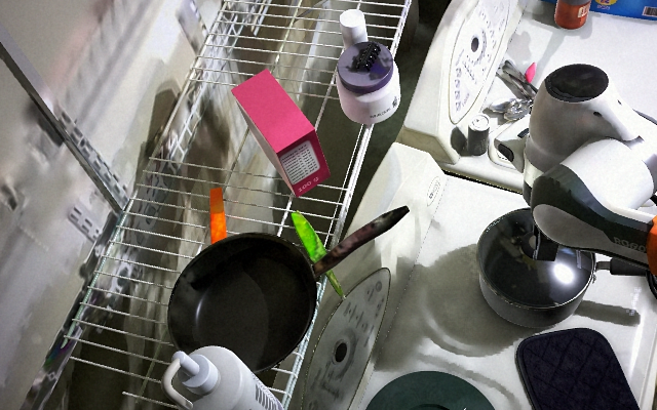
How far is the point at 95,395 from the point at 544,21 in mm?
1213

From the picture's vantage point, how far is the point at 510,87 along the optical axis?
1433mm

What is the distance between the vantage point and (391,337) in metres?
1.204

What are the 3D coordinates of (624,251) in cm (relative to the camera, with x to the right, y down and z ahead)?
(31.0, 4.9, 69.6)

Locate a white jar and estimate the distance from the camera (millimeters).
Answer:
(378, 103), 1020 millimeters

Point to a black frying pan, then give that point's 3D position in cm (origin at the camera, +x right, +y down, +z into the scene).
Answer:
[273,277], at (-7.9, 10.4, 95.9)

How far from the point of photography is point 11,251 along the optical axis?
855 mm

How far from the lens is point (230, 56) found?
4.457 ft

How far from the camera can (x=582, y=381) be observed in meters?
1.106

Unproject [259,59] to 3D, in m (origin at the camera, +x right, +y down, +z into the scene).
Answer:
(-0.156, -0.327, 1.498)

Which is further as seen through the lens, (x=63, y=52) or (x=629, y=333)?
(x=629, y=333)

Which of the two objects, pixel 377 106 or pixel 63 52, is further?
pixel 377 106

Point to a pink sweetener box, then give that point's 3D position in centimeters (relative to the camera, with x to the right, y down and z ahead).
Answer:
[267,125], at (-8.6, -11.2, 93.5)

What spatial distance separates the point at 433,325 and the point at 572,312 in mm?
239

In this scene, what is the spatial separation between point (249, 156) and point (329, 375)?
2.045 ft

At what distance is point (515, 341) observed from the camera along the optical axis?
1164mm

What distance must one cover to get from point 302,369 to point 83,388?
35.0 cm

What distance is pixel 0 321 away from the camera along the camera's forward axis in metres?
0.857

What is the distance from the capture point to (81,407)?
3.483ft

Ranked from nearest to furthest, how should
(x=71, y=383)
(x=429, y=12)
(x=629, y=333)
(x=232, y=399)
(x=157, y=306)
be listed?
(x=232, y=399) < (x=71, y=383) < (x=629, y=333) < (x=157, y=306) < (x=429, y=12)
